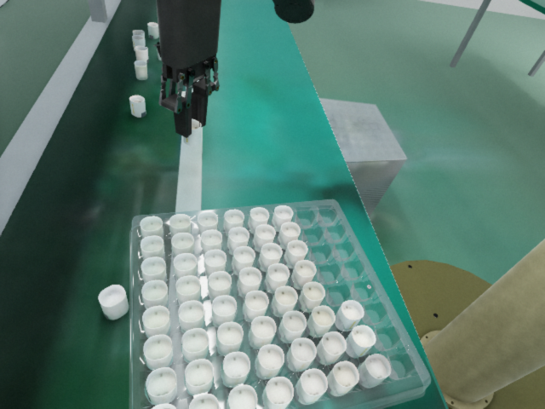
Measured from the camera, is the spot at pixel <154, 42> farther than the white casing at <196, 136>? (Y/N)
Y
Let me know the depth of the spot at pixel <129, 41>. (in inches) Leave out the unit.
38.6
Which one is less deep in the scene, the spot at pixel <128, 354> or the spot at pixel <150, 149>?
spot at pixel <128, 354>
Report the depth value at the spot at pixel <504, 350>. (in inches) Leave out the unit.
25.9
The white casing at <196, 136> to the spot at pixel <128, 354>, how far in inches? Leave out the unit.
13.1
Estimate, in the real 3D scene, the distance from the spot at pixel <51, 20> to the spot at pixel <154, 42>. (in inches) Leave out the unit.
11.8
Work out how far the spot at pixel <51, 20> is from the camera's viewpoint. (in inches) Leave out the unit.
39.4
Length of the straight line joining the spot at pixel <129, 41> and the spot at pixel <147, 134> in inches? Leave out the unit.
17.4
